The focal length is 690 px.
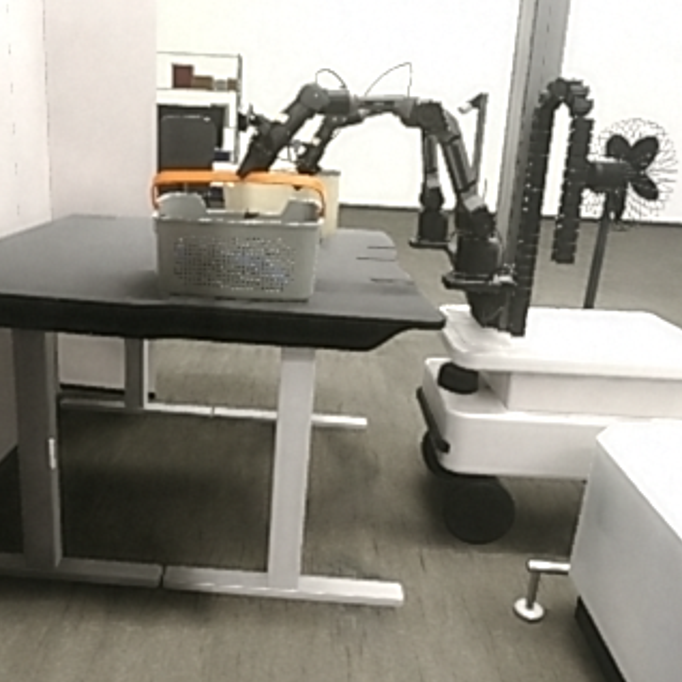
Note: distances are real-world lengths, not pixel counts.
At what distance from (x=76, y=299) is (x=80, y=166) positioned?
52.40 inches

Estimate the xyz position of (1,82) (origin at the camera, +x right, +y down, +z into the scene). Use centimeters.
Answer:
(-100.2, -76.3, 190.9)

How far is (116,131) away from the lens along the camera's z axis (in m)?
2.442

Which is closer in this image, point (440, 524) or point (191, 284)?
point (191, 284)

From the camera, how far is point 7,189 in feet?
6.570

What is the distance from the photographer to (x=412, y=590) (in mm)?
1777

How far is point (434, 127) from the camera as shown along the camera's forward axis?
148.8cm

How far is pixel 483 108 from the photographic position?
184.3cm

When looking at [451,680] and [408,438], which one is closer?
[451,680]

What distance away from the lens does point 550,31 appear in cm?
172.4

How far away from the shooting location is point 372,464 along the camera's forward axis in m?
2.404

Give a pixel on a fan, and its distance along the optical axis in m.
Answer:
[601,176], 2.525 m

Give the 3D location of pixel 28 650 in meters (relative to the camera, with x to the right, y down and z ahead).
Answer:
(-0.672, 0.668, 1.422)

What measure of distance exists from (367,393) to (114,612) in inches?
64.86

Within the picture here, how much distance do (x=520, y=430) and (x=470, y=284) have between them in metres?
0.461

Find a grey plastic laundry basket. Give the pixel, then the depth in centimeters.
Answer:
(305, 236), 141.5 centimeters

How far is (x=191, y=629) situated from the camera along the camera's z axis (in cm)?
154.7

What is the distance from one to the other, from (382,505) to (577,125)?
1.204m

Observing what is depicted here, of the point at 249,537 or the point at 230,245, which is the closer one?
the point at 230,245
